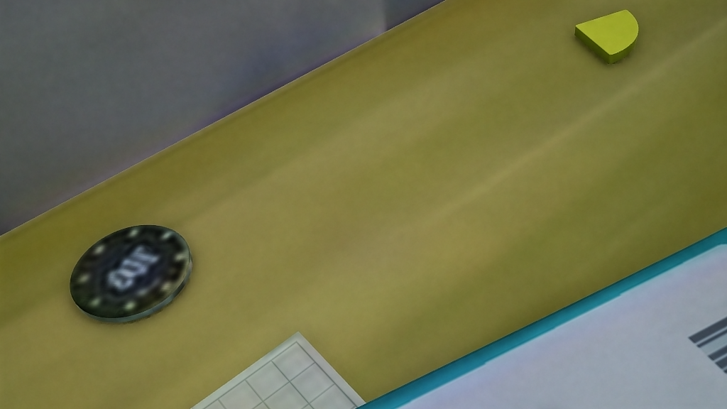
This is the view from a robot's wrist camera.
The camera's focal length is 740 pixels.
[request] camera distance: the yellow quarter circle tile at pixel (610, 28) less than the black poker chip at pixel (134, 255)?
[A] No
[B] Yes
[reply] [A]
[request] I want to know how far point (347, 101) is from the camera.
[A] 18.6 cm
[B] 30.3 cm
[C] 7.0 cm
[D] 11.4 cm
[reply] [B]
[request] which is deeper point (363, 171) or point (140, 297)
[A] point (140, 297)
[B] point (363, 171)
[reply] [B]
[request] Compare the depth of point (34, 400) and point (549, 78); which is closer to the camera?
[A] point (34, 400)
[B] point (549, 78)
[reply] [A]
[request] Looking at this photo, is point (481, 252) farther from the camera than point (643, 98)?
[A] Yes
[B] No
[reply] [B]
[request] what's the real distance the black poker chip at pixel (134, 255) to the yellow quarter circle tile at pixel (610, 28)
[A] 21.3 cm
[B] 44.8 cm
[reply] [A]
